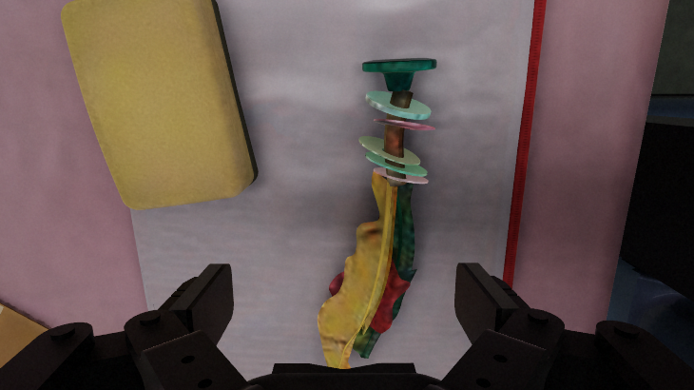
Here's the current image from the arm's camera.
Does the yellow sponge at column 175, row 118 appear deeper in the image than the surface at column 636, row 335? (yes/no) Yes
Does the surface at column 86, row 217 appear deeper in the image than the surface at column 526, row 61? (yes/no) Yes
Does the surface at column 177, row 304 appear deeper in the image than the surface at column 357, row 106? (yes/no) No
